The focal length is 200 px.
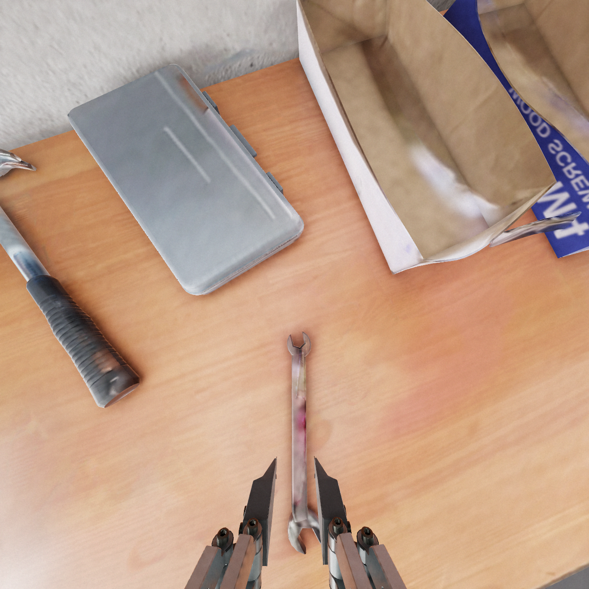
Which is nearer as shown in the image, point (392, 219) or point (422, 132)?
point (392, 219)

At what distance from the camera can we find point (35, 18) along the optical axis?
17.3cm

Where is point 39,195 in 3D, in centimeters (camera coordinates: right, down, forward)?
(-29.2, -11.4, 22.4)

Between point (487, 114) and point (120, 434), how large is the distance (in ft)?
1.50

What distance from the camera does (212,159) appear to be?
18.9cm

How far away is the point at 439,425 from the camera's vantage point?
18.8cm

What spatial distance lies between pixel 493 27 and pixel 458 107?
0.613ft

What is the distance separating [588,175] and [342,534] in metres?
0.33

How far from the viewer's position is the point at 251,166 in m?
0.19

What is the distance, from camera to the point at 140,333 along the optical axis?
0.20 m

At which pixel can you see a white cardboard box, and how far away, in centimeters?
(428, 112), 23.3 centimeters

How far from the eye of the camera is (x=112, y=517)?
178mm

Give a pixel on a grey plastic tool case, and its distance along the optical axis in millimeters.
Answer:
[163, 172], 187 millimeters

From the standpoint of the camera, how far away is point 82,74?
0.696ft

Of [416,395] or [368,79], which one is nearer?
[416,395]

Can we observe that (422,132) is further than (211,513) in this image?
Yes

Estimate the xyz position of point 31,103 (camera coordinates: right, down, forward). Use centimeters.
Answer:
(-29.4, -21.3, 21.8)

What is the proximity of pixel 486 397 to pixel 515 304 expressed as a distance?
10.1cm

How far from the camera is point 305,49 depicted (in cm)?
21.0

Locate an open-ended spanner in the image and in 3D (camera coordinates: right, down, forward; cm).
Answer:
(301, 514), at (0.6, 19.2, 17.0)
